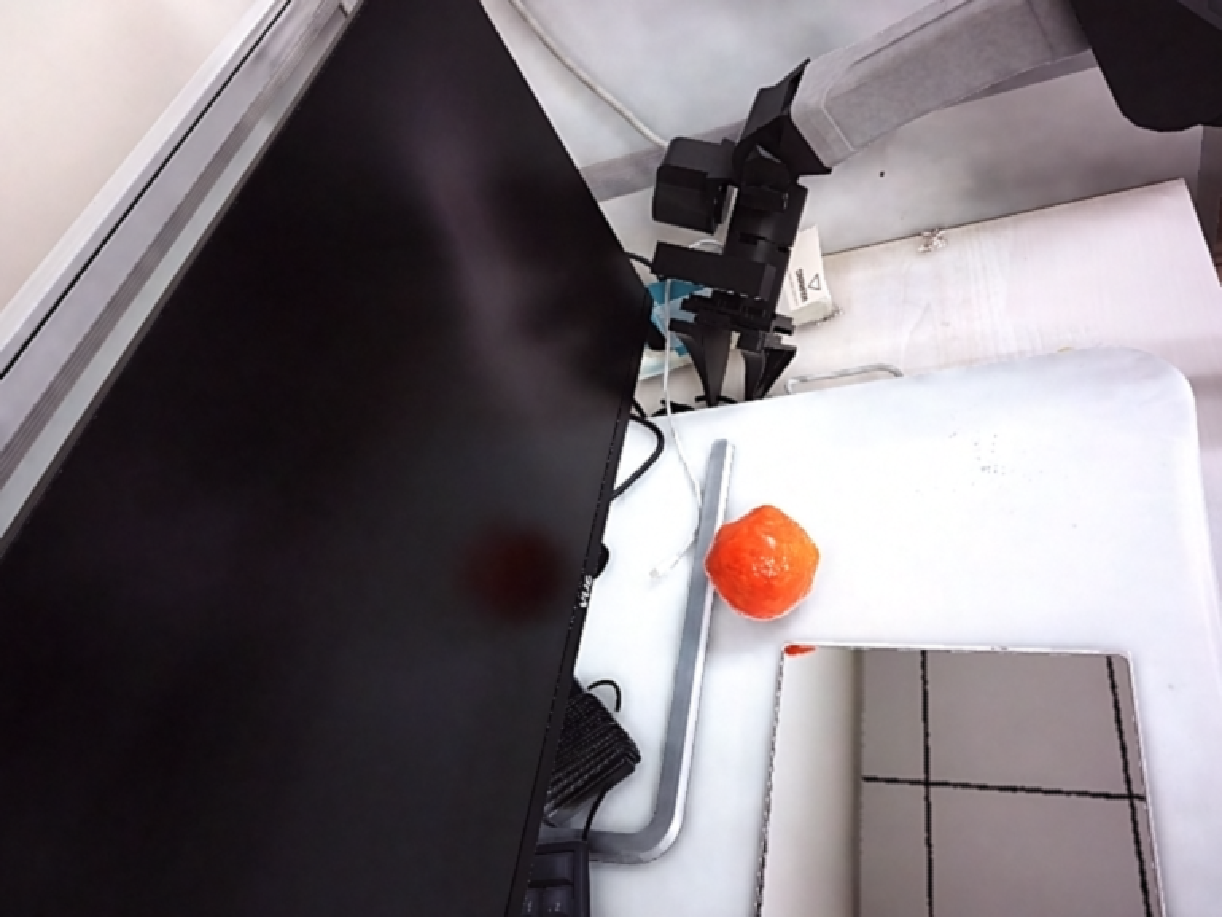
Query: How wide do my fingers need to spread to hold the orange at (770,581)?
[a] 2.8 in
[b] 1.9 in
[c] 0.9 in
[d] 1.3 in
Result: a
Query: How far does the orange at (770,581) lie from the point of view of this shot?
[a] 2.0 in
[b] 4.4 in
[c] 9.6 in
[d] 20.7 in
Result: d
